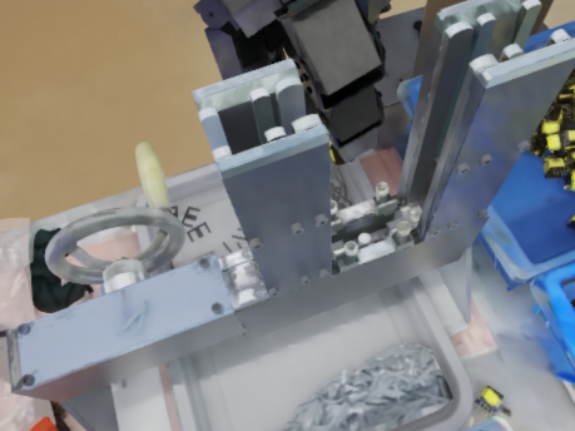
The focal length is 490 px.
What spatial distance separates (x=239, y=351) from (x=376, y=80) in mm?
313

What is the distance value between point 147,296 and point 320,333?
0.20 metres

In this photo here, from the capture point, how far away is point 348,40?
0.24m

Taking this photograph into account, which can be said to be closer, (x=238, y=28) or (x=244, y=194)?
(x=244, y=194)

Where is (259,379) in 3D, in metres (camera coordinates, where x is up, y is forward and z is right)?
(-0.157, 0.467, -0.026)

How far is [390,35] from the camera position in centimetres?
109.4

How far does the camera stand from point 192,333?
346 millimetres

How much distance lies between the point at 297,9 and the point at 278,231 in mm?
108

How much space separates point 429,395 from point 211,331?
0.715ft

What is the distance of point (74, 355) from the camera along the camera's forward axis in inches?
12.90

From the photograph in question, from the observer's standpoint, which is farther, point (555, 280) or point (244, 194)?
point (555, 280)

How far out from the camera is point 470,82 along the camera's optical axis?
21.4 cm

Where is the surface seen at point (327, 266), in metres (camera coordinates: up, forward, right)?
(-0.034, 0.325, 0.027)

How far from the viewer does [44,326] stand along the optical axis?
33.9 centimetres

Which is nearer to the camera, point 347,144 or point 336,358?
point 347,144

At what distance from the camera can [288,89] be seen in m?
0.21

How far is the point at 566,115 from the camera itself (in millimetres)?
525

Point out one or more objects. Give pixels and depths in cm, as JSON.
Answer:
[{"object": "blue bin", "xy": [569, 336], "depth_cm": 38.6}, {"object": "translucent plastic liner", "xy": [3, 247], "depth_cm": 54.1}, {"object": "grey metal machine", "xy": [454, 162], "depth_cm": 25.7}, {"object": "handwheel", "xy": [152, 183], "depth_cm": 42.1}]
